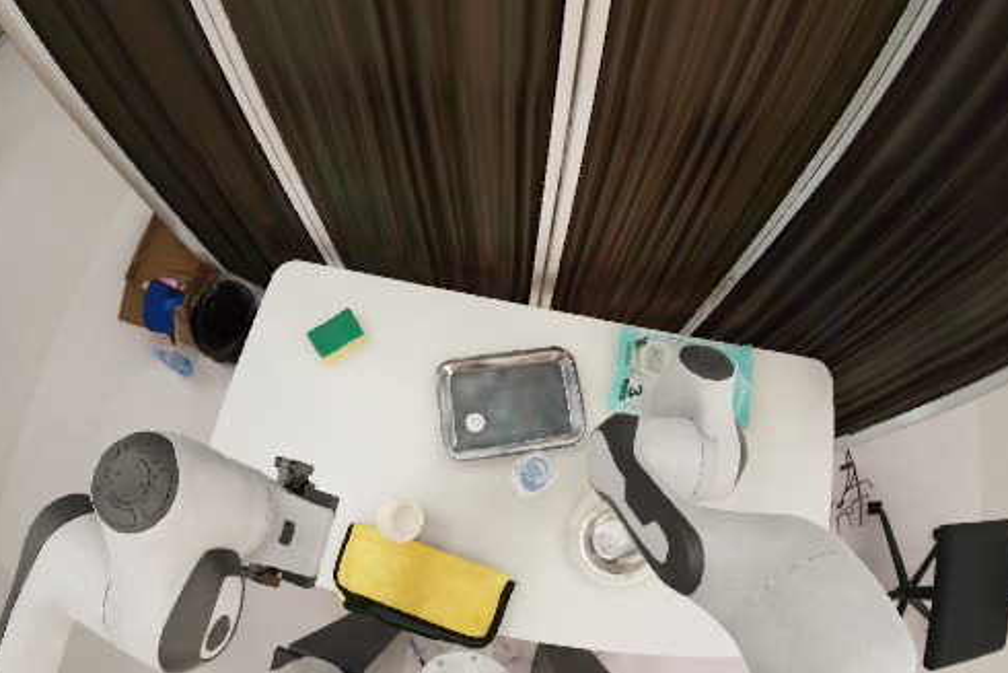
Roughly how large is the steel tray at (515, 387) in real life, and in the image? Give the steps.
True span ≈ 25.5 cm
Edge pixels: (438, 413), (582, 393)
Span in pixels = sqrt((582 - 438)^2 + (413 - 393)^2) = 145 px
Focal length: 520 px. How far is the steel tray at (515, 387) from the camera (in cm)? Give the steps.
Distance = focal length * true span / span in pixels = 520 * 25.5 / 145 = 91.4 cm
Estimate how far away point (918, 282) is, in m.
0.63
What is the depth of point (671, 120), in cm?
70.0
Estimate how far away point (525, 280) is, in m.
1.19
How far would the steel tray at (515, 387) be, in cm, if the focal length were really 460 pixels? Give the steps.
Distance = focal length * true span / span in pixels = 460 * 25.5 / 145 = 80.9 cm
